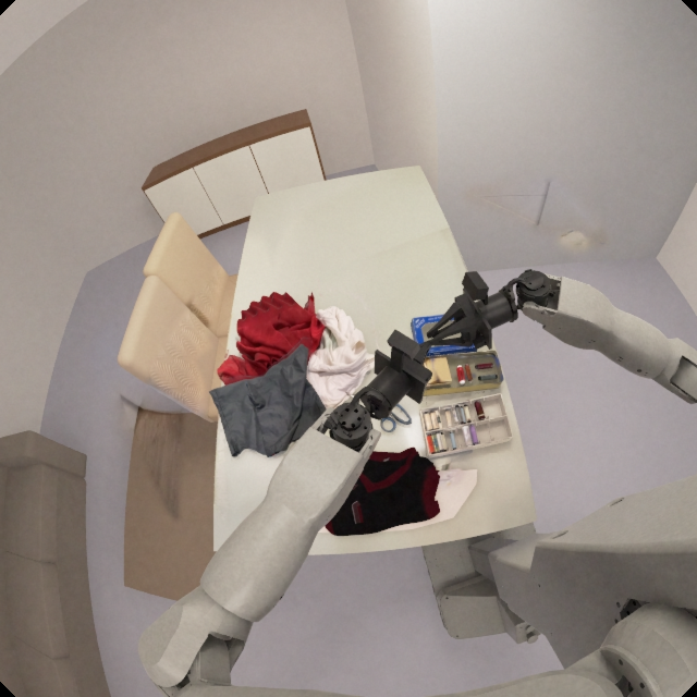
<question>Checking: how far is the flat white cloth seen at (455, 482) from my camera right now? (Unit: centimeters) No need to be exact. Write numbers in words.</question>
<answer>Eighty-one centimetres</answer>
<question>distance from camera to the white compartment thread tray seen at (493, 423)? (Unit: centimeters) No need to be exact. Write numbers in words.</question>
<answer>Eighty-eight centimetres</answer>
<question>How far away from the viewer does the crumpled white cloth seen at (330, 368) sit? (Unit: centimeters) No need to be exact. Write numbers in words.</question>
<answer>One hundred centimetres</answer>
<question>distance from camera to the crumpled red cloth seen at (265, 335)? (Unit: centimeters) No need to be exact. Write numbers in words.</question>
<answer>One hundred eight centimetres</answer>
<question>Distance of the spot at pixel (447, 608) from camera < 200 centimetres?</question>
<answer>Yes</answer>
